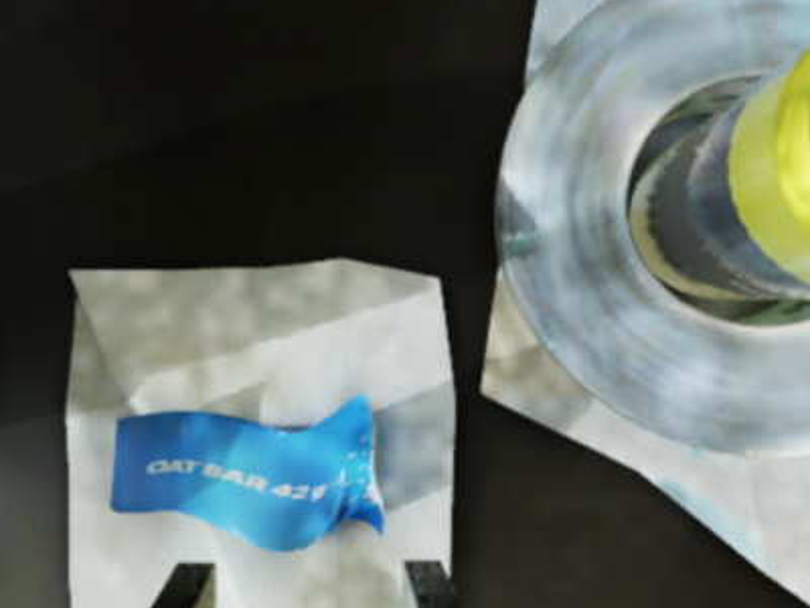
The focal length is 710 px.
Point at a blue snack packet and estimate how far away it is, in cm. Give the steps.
Position in the image: (199, 448)
Opposite edges: (111, 491), (376, 467)
Span in pixels = sqrt((376 - 111)^2 + (491 - 467)^2) = 266 px
Real span ≈ 10.2 cm
Distance from the camera = focal length * real span / span in pixels = 710 * 10.2 / 266 = 27.2 cm
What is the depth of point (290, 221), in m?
0.293
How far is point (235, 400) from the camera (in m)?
0.289
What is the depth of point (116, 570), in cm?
29.6
